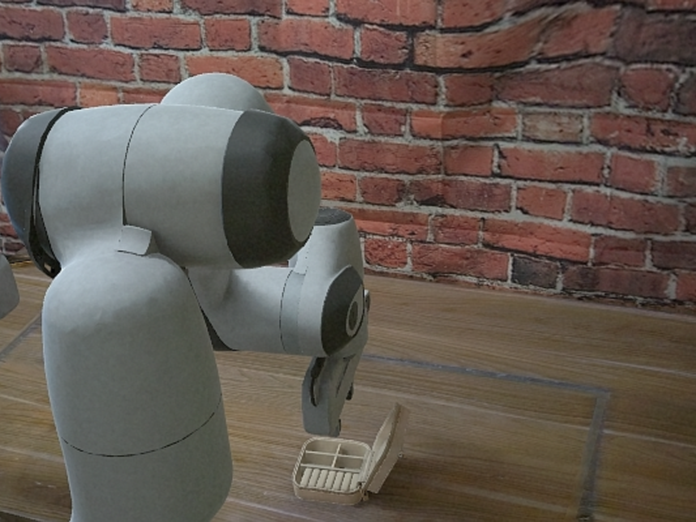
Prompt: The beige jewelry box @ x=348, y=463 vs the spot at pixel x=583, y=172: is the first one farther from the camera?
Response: No

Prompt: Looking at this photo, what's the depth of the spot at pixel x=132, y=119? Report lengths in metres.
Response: 0.56

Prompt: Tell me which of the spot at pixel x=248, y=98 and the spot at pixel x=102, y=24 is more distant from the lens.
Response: spot at pixel x=102, y=24

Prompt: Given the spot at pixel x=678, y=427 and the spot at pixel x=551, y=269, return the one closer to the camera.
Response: spot at pixel x=678, y=427

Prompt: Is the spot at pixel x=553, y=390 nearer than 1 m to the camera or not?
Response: No

